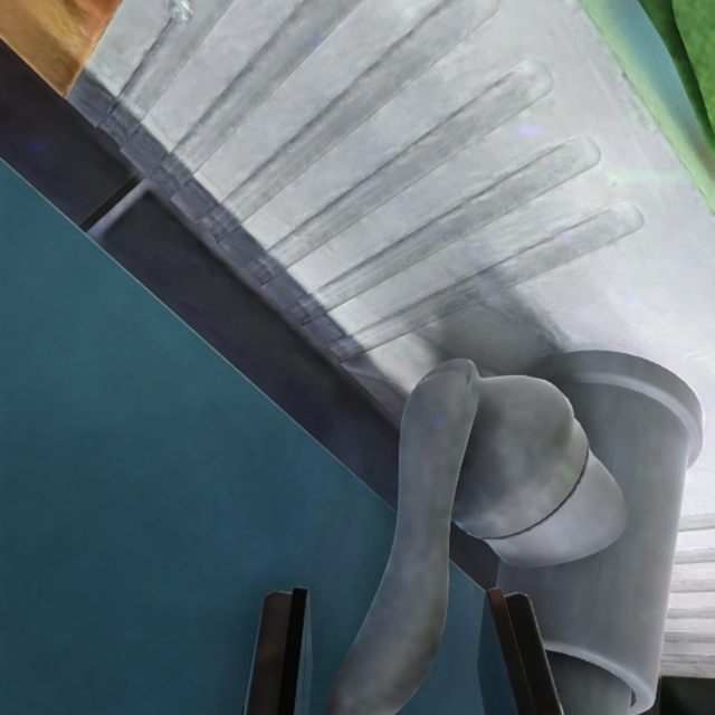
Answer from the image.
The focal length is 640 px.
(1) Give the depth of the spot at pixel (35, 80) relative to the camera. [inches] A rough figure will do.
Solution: About 7 inches.
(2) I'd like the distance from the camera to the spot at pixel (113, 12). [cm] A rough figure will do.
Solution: 15 centimeters or so.
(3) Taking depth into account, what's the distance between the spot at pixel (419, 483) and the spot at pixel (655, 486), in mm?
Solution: About 64 millimeters, straight-line.
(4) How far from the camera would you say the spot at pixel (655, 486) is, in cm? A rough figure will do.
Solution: Its depth is about 15 centimeters.
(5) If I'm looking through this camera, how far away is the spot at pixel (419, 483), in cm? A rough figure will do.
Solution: Estimated at 12 centimeters.
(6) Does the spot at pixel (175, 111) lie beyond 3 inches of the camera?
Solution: yes
